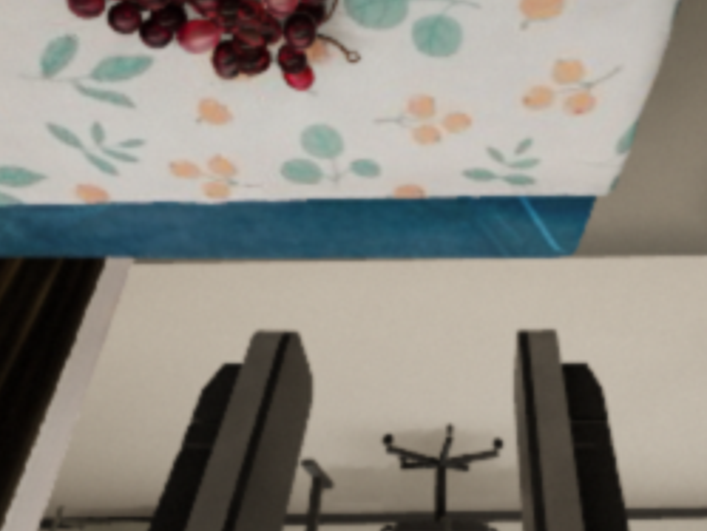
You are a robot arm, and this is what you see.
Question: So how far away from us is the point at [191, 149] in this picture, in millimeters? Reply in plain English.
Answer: It's 454 mm away.

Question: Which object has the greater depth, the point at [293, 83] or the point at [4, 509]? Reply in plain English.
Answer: The farther one is the point at [4, 509].

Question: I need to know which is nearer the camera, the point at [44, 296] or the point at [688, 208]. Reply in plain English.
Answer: The closer one is the point at [44, 296].

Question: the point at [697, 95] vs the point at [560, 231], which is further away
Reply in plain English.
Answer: It's the point at [697, 95].

